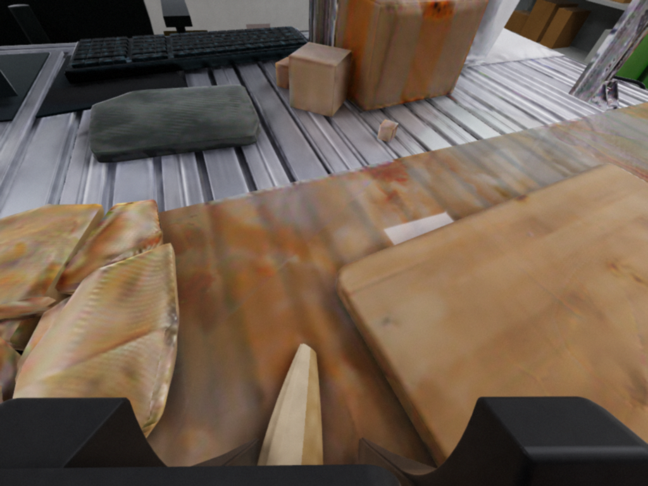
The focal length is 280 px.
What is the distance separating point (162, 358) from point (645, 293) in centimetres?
30.4

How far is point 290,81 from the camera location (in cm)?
33.9

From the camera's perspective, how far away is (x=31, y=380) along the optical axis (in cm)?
10.8

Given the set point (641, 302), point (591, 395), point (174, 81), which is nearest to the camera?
point (591, 395)

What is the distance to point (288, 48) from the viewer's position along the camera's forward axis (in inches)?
18.18

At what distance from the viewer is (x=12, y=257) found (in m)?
0.142

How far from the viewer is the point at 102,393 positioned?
118 millimetres

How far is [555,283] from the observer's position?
192 millimetres

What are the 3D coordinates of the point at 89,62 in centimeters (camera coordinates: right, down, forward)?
(-30.1, -23.2, 35.9)

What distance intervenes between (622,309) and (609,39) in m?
0.439

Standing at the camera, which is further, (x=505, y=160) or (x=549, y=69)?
(x=549, y=69)

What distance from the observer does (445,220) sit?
9.73 inches

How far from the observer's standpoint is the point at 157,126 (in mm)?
287

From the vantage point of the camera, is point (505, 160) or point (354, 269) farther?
point (505, 160)

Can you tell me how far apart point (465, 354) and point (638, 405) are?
0.287 ft

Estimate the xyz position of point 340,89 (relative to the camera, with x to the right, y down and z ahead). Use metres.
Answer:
(0.020, -0.191, 0.348)

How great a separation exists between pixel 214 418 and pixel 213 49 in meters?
0.482
